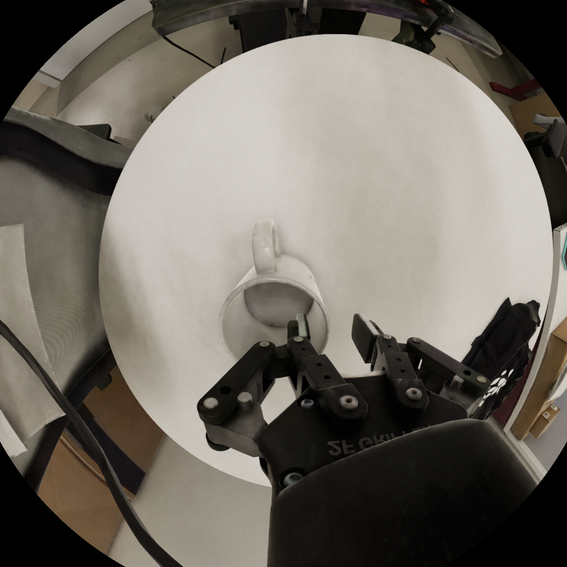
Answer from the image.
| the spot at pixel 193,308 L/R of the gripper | left |
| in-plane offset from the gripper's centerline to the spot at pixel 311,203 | 0.2 inches left, 3.8 inches up |
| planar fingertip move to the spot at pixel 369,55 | 3.0 inches right, 12.5 inches up |
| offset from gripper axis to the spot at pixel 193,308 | 5.7 inches left, 0.8 inches down |
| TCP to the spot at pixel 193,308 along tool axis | 3.3 inches |
